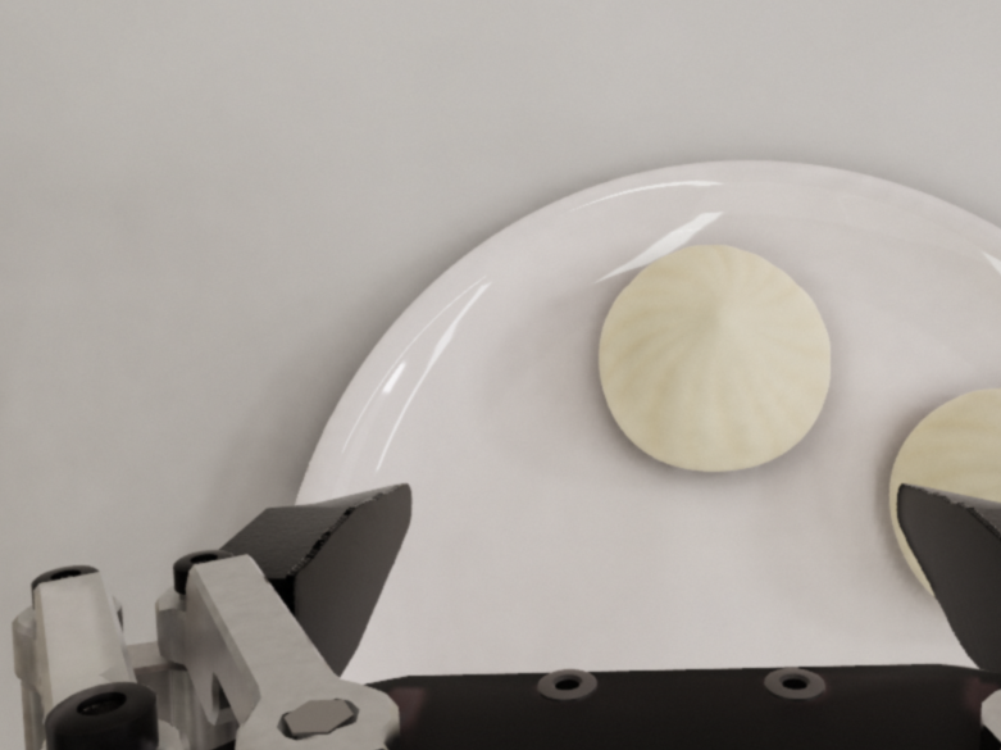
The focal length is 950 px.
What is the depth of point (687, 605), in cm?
31.8
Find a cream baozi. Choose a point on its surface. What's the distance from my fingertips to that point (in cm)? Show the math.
Where the fingertips would meet: at (653, 489), depth ≈ 17.8 cm
Cream baozi: at (704, 357), depth ≈ 30.7 cm
Ahead = object depth - fingertip depth = 30.7 - 17.8 = 12.9 cm
Right of the fingertips ≈ 2.0 cm
Down from the fingertips ≈ -1.6 cm
Distance = sqrt(ahead^2 + right^2 + down^2) = sqrt(12.9^2 + 2.0^2 + (-1.6)^2) = 13.2 cm
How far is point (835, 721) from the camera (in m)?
0.08
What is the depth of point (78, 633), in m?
0.08
